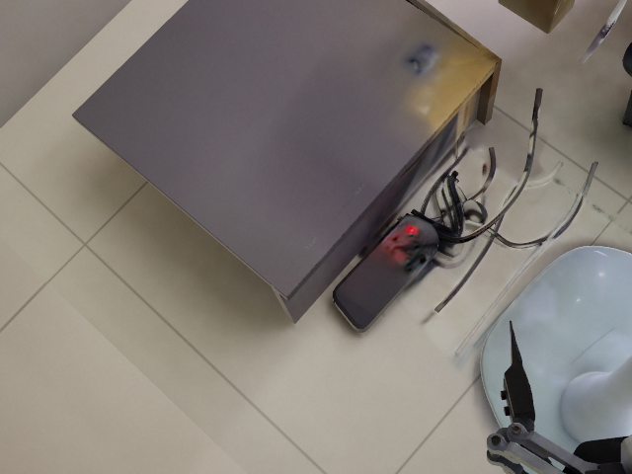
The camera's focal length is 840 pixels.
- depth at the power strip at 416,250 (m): 1.25
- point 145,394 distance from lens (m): 1.26
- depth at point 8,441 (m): 1.27
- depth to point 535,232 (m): 1.27
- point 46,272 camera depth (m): 1.35
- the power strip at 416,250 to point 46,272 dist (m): 0.59
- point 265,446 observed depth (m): 1.21
